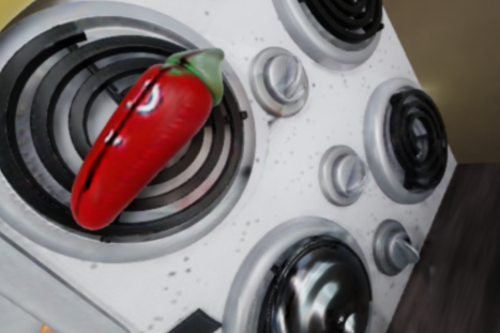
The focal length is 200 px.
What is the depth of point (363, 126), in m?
0.20
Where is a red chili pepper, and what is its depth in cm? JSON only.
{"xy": [186, 92], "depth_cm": 7.5}
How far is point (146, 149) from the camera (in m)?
0.07
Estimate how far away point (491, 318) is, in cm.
16.1
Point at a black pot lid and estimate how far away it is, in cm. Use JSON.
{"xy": [308, 301], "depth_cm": 12.0}
